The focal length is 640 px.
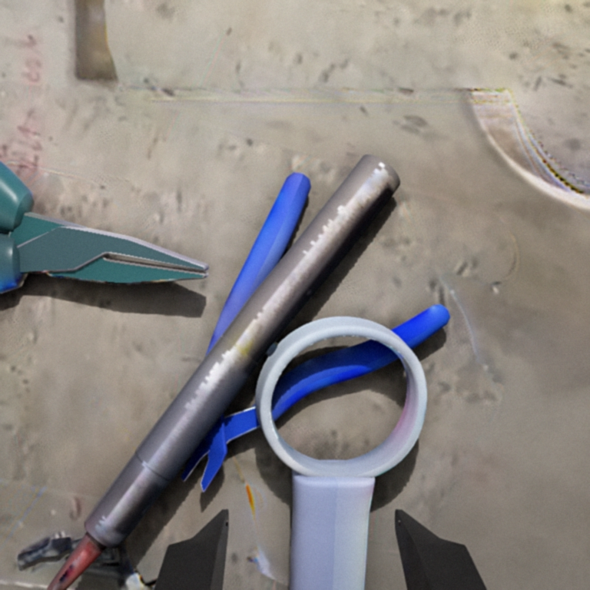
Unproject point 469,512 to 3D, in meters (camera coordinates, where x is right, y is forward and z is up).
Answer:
(0.072, 0.264, -0.090)

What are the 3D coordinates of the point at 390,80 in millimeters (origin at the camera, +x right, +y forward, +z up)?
(38, 252, 85)

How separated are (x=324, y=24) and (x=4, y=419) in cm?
19.6

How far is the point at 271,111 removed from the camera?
0.815 ft

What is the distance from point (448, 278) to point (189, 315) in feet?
0.34

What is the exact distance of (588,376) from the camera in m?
0.27

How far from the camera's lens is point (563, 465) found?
0.877 ft

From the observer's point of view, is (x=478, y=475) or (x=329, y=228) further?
(x=478, y=475)

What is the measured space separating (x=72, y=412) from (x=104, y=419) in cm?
1.3

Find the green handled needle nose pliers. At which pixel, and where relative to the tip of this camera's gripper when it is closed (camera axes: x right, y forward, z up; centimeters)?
(68,253), offset (-8.7, 3.4, 8.2)

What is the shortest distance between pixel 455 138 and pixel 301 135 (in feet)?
0.20

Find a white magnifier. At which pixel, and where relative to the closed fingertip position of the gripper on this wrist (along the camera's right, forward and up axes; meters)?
[313,407], offset (0.001, 0.042, 0.026)

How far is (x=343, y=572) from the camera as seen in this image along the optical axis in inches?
9.37

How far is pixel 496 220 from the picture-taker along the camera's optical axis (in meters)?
0.26

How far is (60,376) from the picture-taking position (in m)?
0.24

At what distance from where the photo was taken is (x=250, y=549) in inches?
10.07

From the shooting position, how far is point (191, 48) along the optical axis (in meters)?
0.24

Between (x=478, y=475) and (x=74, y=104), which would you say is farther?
(x=478, y=475)

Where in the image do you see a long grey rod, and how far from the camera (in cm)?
(295, 279), 23.0 cm
